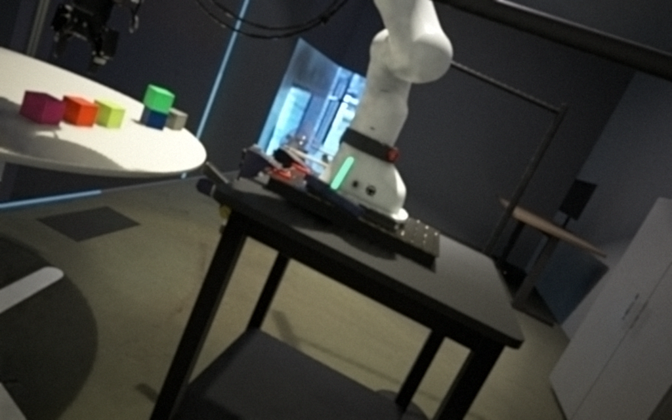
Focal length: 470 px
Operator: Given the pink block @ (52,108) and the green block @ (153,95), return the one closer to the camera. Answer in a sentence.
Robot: In this photo, of the pink block @ (52,108) and the green block @ (153,95), the one closer to the camera is the pink block.
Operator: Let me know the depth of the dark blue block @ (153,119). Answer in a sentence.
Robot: In camera coordinates, the dark blue block @ (153,119) has a depth of 128.5 centimeters.
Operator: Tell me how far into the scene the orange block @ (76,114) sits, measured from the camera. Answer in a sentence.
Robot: In this image, the depth of the orange block @ (76,114) is roughly 100.9 centimeters.
